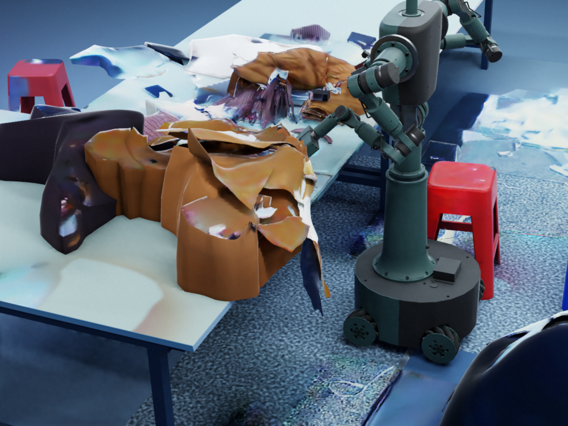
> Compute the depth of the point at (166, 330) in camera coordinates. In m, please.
2.93 metres
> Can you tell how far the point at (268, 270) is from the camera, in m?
3.14 metres
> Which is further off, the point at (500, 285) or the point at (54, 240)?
the point at (500, 285)
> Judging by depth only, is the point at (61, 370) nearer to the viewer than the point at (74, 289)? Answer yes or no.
no
